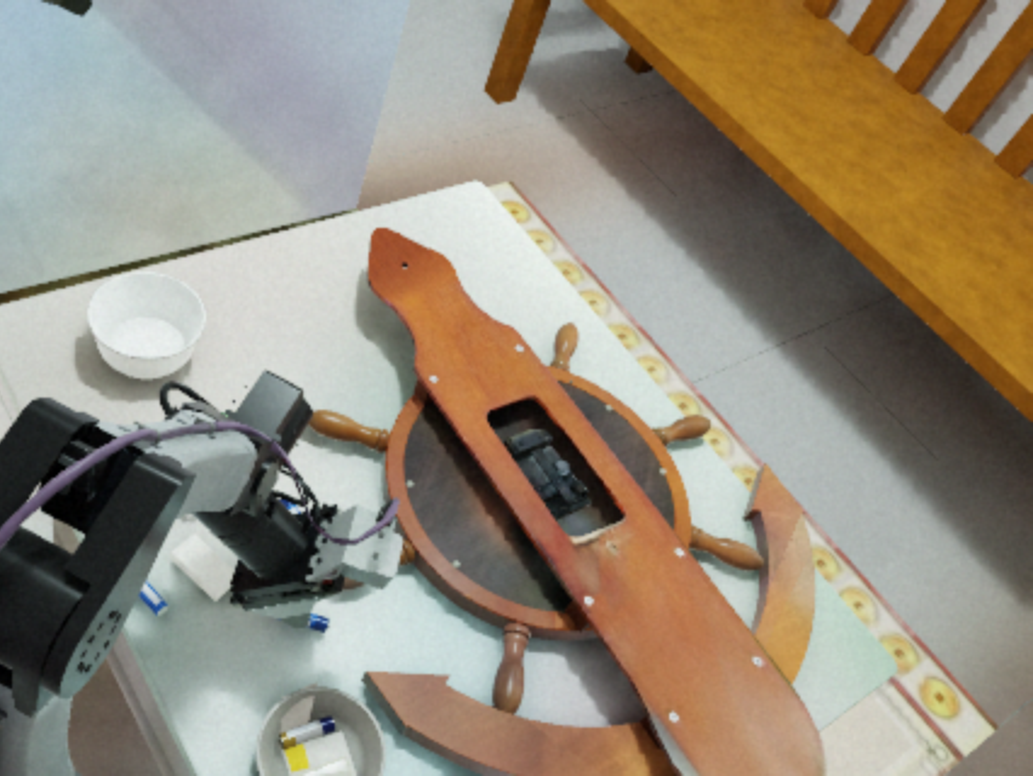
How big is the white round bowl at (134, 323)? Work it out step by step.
True span ~ 11.9 cm
Opposite edges: (90, 324), (206, 324)
Span in pixels = 206 - 90 = 116 px
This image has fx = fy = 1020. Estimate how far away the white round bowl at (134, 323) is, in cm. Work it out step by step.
Depth = focal length * true span / span in pixels = 1020 * 11.9 / 116 = 104.6 cm
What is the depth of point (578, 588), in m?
0.97
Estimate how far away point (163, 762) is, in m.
1.17
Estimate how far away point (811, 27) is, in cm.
226.4
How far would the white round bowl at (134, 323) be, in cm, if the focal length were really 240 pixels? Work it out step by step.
Depth = focal length * true span / span in pixels = 240 * 11.9 / 116 = 24.6 cm
